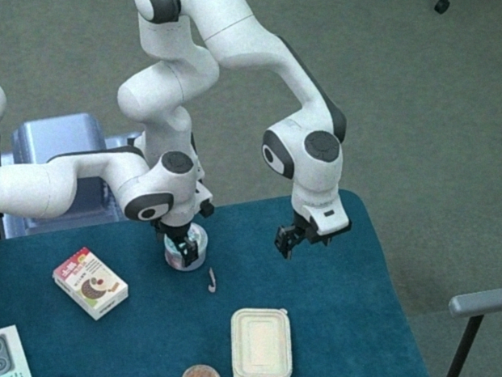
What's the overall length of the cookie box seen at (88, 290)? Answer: About 0.16 m.
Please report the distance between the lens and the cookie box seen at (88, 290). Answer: It's about 2.70 m away.
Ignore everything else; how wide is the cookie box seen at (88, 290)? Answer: My estimate is 0.11 m.
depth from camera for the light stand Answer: The light stand sits about 1.61 m away.
